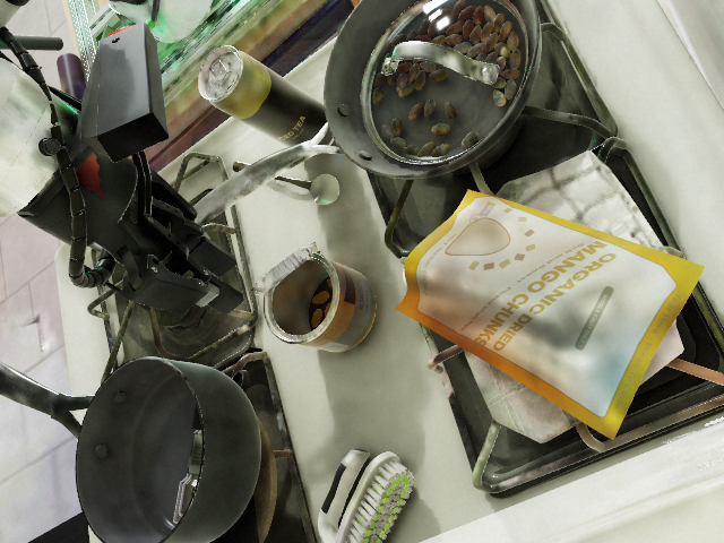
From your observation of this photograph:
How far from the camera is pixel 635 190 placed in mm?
620

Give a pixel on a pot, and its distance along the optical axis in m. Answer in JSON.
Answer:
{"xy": [130, 506], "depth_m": 0.732}

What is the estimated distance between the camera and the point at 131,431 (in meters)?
0.760

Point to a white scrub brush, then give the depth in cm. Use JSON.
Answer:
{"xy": [380, 476], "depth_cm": 65.4}

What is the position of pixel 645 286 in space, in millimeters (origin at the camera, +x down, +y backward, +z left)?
(10, -519, -188)

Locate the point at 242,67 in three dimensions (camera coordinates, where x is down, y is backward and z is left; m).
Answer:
(-0.180, -0.689, 0.105)

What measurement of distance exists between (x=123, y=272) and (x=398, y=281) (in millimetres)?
415

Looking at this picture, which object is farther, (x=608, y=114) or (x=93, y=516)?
(x=93, y=516)

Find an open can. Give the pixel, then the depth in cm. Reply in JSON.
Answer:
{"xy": [350, 301], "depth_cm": 69.1}

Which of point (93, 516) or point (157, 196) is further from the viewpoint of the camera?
point (93, 516)

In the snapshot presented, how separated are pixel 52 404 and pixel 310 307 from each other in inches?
10.19

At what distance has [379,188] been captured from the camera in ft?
2.493

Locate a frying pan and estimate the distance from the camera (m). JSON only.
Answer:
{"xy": [342, 122], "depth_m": 0.714}

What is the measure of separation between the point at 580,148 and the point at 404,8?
8.26 inches

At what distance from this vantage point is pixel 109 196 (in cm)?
51.9

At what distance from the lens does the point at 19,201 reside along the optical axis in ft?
1.604

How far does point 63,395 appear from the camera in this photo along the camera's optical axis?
73.3 centimetres

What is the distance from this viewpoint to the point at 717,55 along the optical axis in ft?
2.543

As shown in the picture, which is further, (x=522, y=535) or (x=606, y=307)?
(x=606, y=307)

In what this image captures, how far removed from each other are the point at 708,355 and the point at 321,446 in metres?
0.347

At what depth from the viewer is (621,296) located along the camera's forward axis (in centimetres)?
52.2

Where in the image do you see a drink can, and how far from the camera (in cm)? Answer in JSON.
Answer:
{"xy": [292, 125], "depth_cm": 75.3}
